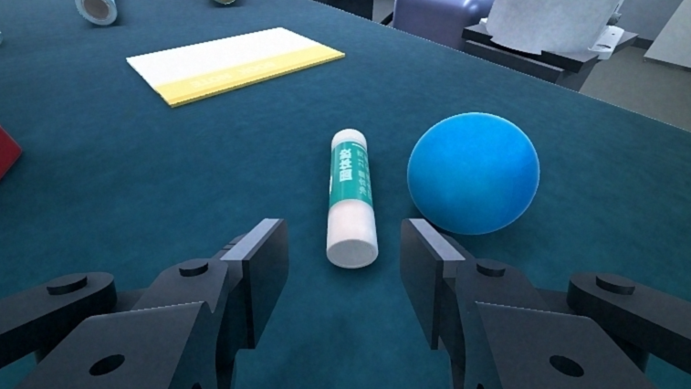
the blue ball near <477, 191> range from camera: 12.5 cm
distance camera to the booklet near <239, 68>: 32.3 cm
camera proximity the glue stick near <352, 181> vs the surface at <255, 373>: the surface at <255, 373>
